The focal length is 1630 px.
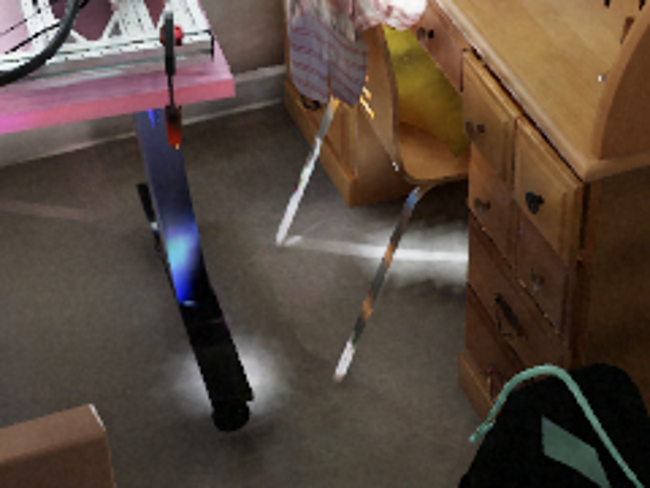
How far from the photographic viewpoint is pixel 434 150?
2652 mm

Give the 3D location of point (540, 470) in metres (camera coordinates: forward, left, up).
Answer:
(2.122, -0.282, -0.295)

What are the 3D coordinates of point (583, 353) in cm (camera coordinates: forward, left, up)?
(229.5, -36.7, -15.5)

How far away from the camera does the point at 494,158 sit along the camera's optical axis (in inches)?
91.67

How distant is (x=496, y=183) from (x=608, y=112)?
0.380m

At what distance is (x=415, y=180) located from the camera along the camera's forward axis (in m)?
2.580

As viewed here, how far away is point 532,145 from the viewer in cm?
219.4

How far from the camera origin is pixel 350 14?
2354mm

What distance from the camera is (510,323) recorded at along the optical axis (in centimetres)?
247.1

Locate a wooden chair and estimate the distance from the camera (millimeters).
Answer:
(413, 153), 2642 millimeters

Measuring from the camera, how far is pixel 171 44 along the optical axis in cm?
216.8

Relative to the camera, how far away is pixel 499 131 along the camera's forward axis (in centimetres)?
228.0
